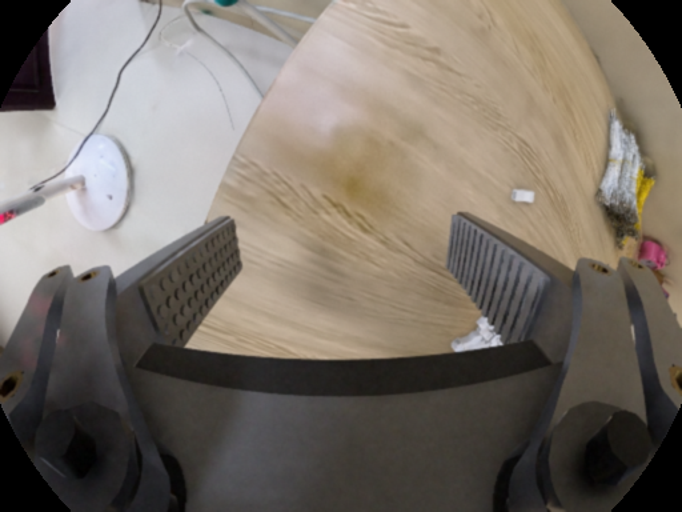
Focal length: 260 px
Measure the sideways offset of the spot at (556, 98) from the jaws.
(A) right by 22 centimeters
(B) left by 22 centimeters
-> (A) right by 22 centimeters
side-to-side offset of the spot at (233, 342) from fingertips
(A) right by 10 centimeters
(B) left by 10 centimeters
-> (B) left by 10 centimeters
depth of the spot at (233, 342)
(A) 13 centimeters
(B) 20 centimeters
(C) 8 centimeters
-> (B) 20 centimeters
